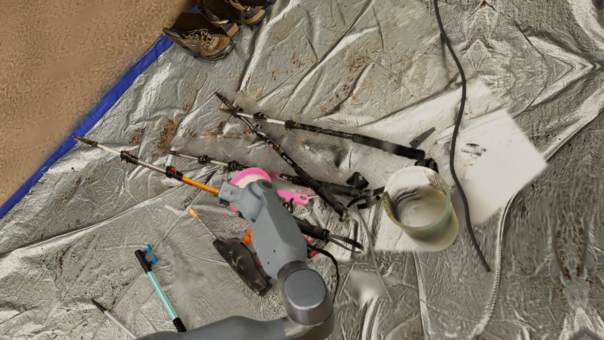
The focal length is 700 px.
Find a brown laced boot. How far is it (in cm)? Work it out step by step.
Location: (219, 48)
Opposite edges: (176, 19), (226, 57)
Apparent size = sqrt((226 - 176)**2 + (57 - 19)**2) = 63 px
True size ~ 22.1 cm
Depth = focal length * true size / apparent size = 700 * 22.1 / 63 = 245.6 cm
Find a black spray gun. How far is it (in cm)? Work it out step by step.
Location: (253, 273)
Opposite edges: (221, 255), (240, 239)
Apparent size = sqrt((240 - 221)**2 + (255 - 239)**2) = 25 px
True size ~ 7.7 cm
Depth = focal length * true size / apparent size = 700 * 7.7 / 25 = 215.6 cm
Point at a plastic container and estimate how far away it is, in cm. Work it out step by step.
Location: (422, 198)
Opposite edges: (402, 228), (447, 184)
Apparent size = sqrt((447 - 402)**2 + (228 - 184)**2) = 63 px
True size ~ 16.4 cm
Depth = focal length * true size / apparent size = 700 * 16.4 / 63 = 182.2 cm
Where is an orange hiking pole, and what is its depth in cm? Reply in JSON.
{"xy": [174, 173], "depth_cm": 191.1}
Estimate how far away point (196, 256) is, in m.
2.224
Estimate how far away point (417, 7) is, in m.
2.284
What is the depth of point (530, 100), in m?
2.036
